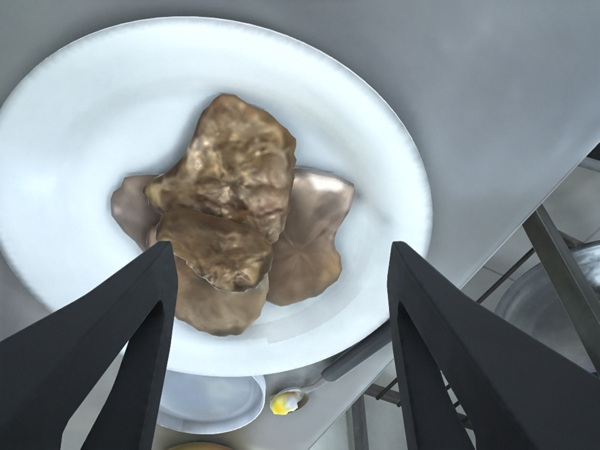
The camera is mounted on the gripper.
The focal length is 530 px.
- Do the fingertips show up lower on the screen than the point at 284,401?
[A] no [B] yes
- [A]
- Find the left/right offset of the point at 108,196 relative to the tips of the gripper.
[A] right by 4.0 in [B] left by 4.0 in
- [B]
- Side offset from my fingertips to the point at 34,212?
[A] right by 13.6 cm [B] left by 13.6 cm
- [B]
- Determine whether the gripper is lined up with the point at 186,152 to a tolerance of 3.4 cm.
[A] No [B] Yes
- [A]
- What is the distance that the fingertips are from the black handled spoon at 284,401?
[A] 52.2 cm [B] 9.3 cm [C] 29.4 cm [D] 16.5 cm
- [C]
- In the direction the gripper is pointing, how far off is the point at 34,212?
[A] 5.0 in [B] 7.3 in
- [A]
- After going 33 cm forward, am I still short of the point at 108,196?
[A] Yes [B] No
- [B]
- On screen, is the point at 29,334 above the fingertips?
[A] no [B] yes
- [A]
